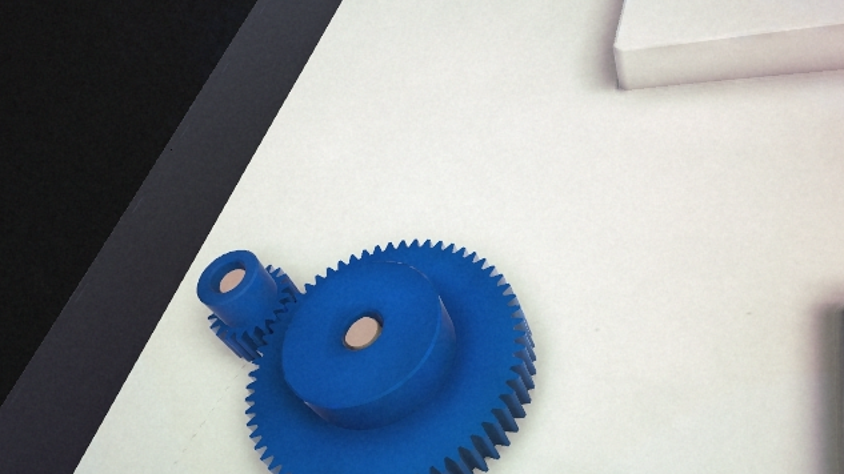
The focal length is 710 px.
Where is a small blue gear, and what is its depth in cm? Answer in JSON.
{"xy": [239, 308], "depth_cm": 15.9}
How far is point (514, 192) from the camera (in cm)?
17.4
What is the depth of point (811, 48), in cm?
15.6
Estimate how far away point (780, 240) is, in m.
0.139
